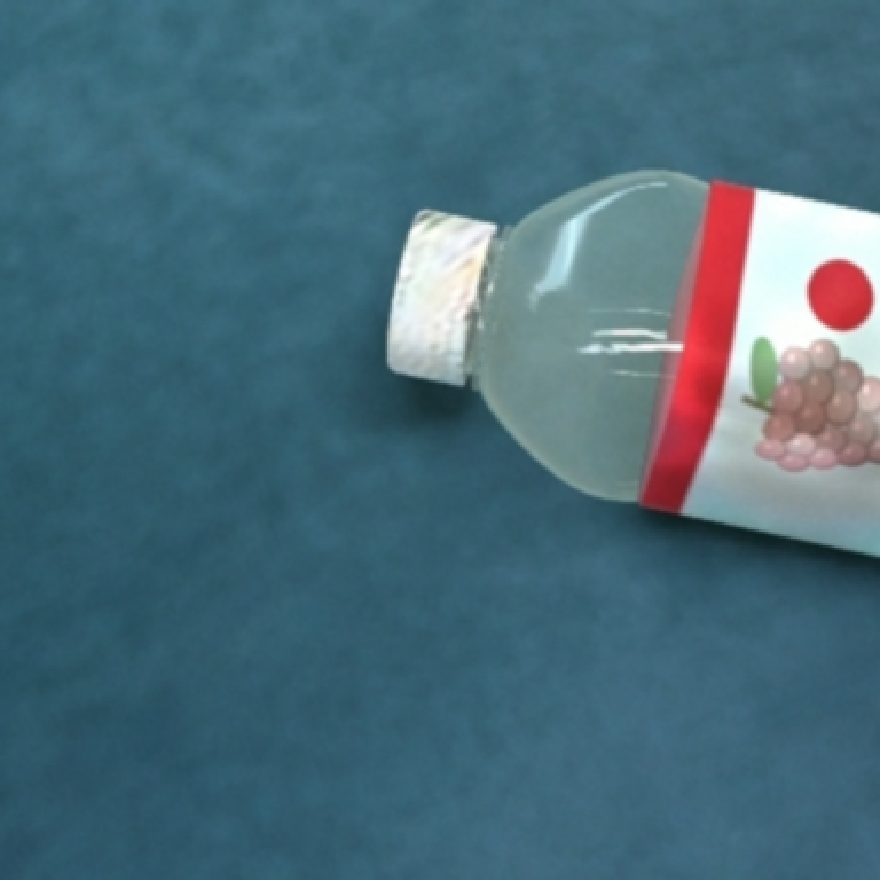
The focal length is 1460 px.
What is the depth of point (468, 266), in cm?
31.3
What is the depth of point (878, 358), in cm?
29.3
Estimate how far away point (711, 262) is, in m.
0.302
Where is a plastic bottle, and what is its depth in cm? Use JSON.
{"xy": [729, 376], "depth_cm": 29.1}
